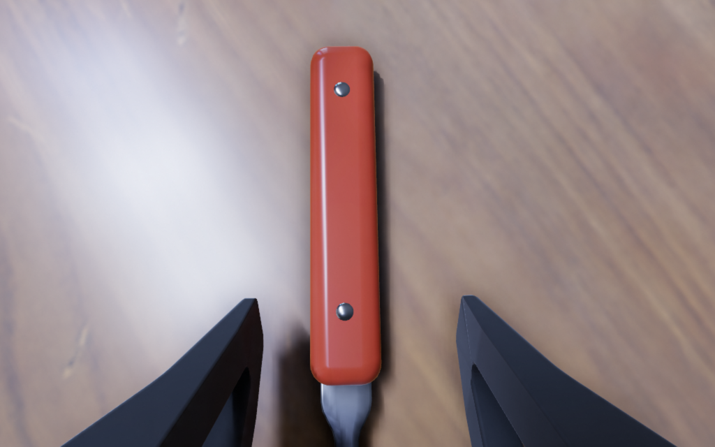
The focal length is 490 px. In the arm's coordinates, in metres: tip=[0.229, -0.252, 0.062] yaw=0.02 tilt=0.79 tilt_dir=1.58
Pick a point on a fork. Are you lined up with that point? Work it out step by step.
Fork: pixel (331, 263)
Spot straight below the gripper: (359, 317)
Offset right in the image ≈ -0.007 m
Offset up in the image ≈ 0.013 m
Image right, in the arm's axes = (cos(yaw), sin(yaw)) = (cos(0.02), sin(0.02)) = (1.000, 0.020)
Image up, in the arm's axes = (-sin(yaw), cos(yaw)) = (-0.020, 1.000)
Move = offset right * image right + offset up * image up = -0.007 * (1.000, 0.020) + 0.013 * (-0.020, 1.000) = (-0.007, 0.013) m
Goal = tip + move = (0.229, -0.252) + (-0.007, 0.013) = (0.222, -0.239) m
Length of the move = sqrt((-0.007)^2 + 0.013^2) = 0.015 m
Lined up (within 0.02 m)? 0.015 < 0.02, so yes
